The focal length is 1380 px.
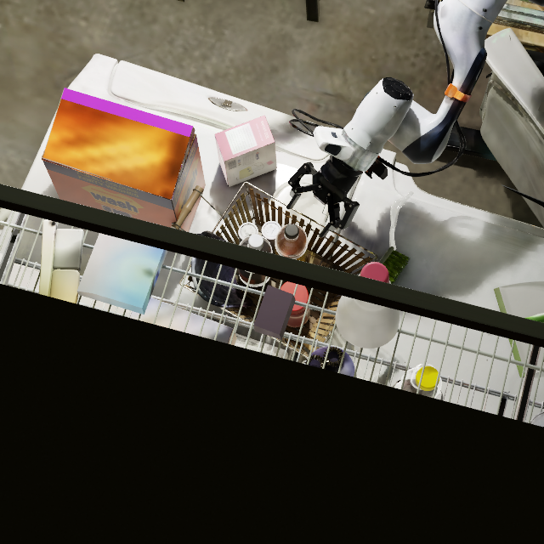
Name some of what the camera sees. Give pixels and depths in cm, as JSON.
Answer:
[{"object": "green bristle brush", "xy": [399, 262], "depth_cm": 293.9}, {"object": "pink box", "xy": [249, 149], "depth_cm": 288.7}]

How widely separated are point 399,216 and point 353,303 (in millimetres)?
949

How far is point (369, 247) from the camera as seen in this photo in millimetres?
2973

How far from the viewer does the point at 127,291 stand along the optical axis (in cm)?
217.8

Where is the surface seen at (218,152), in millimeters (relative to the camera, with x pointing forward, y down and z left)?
(2978, -257, 116)

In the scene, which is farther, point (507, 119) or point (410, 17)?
point (410, 17)

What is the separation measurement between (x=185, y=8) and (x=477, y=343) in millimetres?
1770

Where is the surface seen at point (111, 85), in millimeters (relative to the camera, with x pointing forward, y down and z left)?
(3137, -424, 364)

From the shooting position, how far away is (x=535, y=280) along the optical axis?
2.943m

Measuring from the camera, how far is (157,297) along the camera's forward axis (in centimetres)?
261.0

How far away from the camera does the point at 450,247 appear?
2.971 metres

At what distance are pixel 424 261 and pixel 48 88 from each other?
64.01 inches

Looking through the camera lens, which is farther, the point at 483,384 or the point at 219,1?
the point at 219,1

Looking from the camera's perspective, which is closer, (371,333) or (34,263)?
(371,333)

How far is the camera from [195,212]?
2986 millimetres

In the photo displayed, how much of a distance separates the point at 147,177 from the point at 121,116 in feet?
0.449

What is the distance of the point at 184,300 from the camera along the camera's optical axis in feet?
9.610

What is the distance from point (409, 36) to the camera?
4.167 metres
